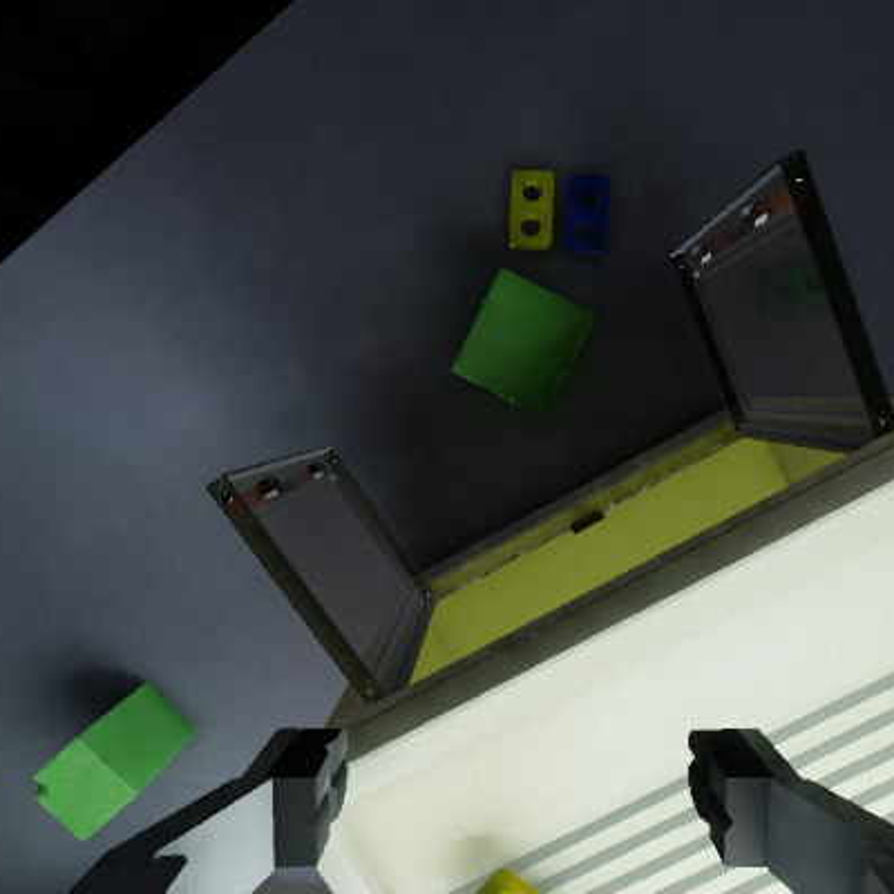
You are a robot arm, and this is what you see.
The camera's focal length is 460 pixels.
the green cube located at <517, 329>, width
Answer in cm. Roughly 5.4 cm.
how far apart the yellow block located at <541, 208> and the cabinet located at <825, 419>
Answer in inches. Roughly 7.7 in.
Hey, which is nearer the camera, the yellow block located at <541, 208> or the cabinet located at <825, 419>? The cabinet.
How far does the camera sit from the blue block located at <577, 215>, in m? Roughly 0.280 m.
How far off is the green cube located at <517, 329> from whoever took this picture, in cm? Roughly 23.4 cm.
